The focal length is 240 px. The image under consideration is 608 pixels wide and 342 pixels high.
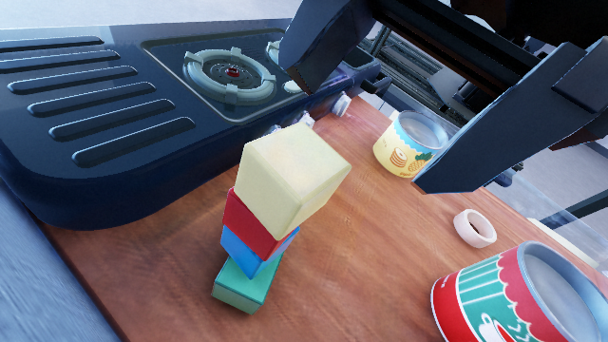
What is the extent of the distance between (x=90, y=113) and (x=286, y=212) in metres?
0.160

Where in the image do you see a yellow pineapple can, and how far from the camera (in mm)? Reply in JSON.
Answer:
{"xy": [400, 157], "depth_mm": 278}

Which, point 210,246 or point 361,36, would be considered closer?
point 361,36

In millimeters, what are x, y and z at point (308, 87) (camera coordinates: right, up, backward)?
(2, 34, -98)

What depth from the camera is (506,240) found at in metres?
0.290

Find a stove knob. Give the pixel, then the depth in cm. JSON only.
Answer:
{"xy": [343, 103], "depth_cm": 31.7}

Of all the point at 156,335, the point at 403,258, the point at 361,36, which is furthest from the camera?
the point at 403,258

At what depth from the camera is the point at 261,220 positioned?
9.3cm

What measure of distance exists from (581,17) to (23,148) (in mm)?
233

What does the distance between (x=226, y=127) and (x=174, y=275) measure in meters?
0.109

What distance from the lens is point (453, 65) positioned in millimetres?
77

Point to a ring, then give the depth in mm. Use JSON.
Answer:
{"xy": [485, 228], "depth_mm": 274}

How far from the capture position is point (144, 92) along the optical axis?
18.1 centimetres

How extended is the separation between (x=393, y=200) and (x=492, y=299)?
0.406 ft

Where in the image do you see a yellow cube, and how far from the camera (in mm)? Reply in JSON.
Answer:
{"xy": [306, 166], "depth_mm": 83}

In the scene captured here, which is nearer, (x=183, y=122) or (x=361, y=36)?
(x=361, y=36)

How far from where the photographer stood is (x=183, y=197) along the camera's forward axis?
0.606ft

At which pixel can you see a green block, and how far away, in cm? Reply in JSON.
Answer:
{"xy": [229, 291], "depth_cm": 13.1}

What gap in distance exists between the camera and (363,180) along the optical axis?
0.271 metres

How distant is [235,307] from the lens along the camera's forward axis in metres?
0.150

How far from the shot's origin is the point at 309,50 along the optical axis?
8.0 cm

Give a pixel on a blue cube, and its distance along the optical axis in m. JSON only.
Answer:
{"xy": [245, 258], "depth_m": 0.125}

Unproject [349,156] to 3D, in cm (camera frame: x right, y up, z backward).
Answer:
(5.5, 1.8, -29.0)
